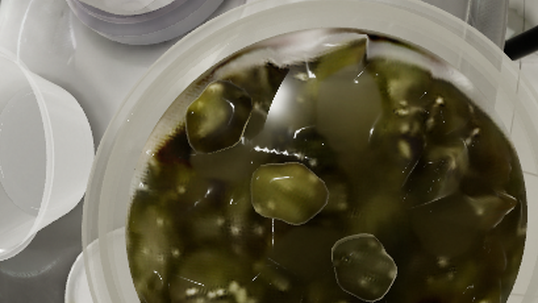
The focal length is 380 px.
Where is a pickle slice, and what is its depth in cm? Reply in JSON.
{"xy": [203, 121], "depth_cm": 13.8}
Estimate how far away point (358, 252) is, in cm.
13.4
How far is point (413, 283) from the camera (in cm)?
14.3
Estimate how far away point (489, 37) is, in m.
0.291
